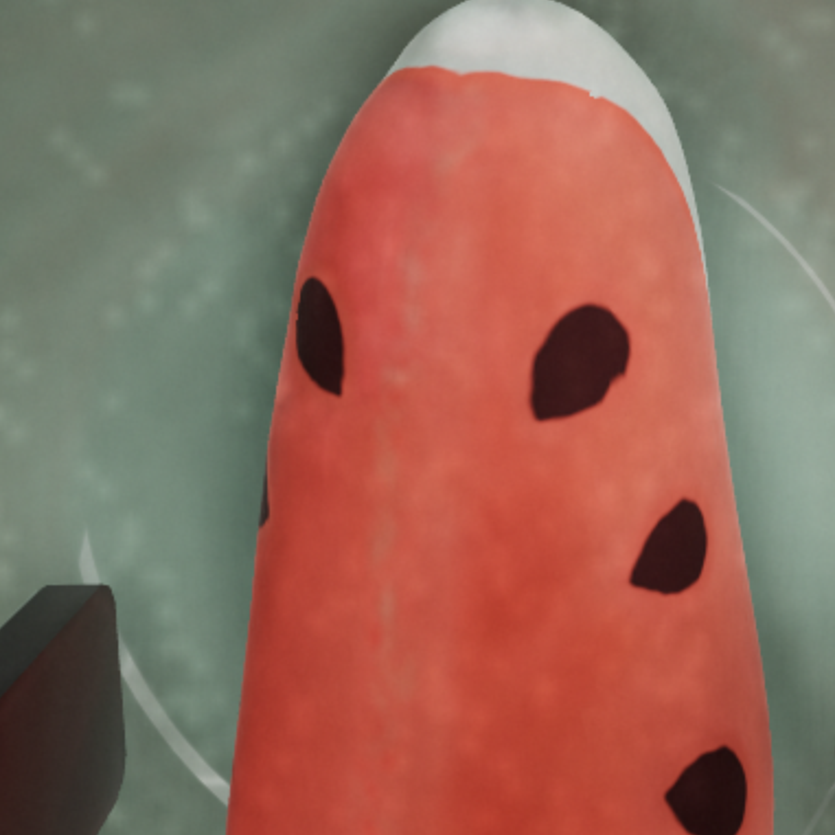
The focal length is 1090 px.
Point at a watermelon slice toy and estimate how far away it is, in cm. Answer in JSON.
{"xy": [415, 559], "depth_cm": 9.0}
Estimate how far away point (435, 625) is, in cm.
8.9
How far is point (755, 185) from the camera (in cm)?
11.7
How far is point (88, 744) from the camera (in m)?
0.095
